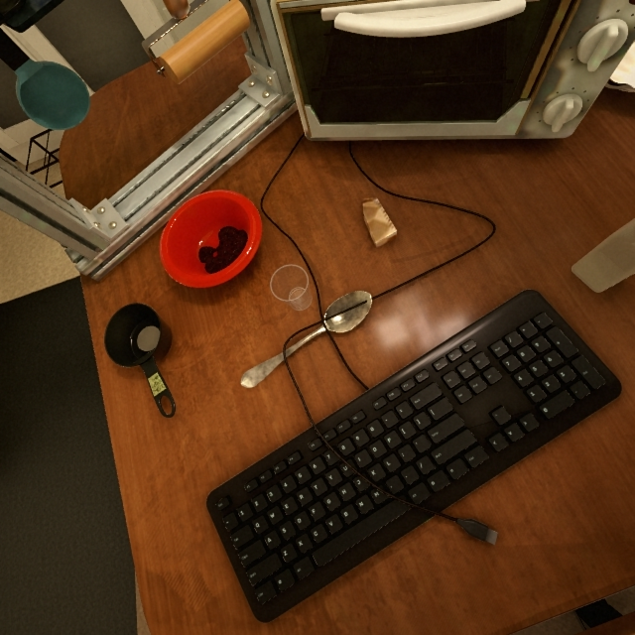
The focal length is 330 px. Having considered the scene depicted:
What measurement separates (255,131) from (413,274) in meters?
0.349

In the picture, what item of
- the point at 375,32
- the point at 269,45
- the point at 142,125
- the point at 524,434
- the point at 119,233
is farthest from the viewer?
the point at 142,125

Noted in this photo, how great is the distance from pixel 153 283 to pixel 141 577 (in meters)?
0.377

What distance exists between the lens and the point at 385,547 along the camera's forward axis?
1.125 feet

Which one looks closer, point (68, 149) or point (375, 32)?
point (375, 32)

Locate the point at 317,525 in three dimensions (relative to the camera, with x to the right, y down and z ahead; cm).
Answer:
(-0.1, 22.1, 35.1)

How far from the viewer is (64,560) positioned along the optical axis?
115.7cm

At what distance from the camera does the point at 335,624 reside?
33.8 centimetres

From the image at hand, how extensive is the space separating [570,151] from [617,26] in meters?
0.162

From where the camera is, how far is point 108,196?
57.3cm

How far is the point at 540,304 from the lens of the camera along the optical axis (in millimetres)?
375

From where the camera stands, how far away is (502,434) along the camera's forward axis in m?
0.349

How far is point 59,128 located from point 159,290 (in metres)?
0.222

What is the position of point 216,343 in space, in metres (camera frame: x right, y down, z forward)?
(-0.138, 0.036, 0.454)

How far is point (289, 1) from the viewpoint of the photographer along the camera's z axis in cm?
32.6

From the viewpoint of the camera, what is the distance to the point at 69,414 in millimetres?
1320

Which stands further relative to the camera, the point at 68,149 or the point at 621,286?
the point at 68,149

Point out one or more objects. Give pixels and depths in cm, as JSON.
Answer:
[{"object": "black keyboard", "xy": [454, 392], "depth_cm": 36.2}, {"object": "teal scoop", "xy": [56, 88], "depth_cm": 38.5}, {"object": "red bowl", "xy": [207, 213], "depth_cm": 48.7}, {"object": "black measuring cup", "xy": [117, 336], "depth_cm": 45.9}, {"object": "small clear cup", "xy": [297, 281], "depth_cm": 43.0}]
